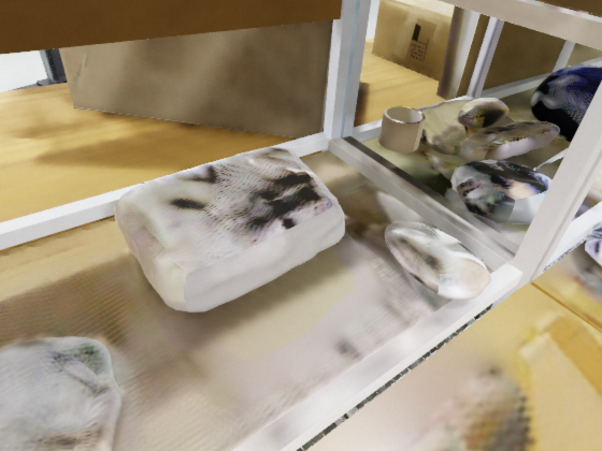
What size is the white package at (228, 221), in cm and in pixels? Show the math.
Physical span ≈ 25.9 cm
Edges: (140, 264), (319, 179)
Span in pixels = √((319 - 140)² + (264 - 179)²) = 198 px
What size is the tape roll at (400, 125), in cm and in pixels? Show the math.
Physical span ≈ 8.0 cm
Edges: (381, 124), (421, 134)
Span in pixels = √((421 - 381)² + (134 - 124)²) = 41 px
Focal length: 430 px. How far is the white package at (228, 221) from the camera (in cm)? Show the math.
Depth = focal length · physical span / span in pixels = 430 · 25.9 / 198 = 56.2 cm
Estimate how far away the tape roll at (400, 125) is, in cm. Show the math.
Depth = focal length · physical span / span in pixels = 430 · 8.0 / 41 = 83.9 cm
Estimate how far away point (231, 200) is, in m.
0.56
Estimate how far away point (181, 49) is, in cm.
78.7
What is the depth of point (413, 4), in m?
1.20
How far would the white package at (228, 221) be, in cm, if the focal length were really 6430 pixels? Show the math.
Depth = focal length · physical span / span in pixels = 6430 · 25.9 / 198 = 841.1 cm
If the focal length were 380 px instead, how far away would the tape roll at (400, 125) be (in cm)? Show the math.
Depth = focal length · physical span / span in pixels = 380 · 8.0 / 41 = 74.1 cm
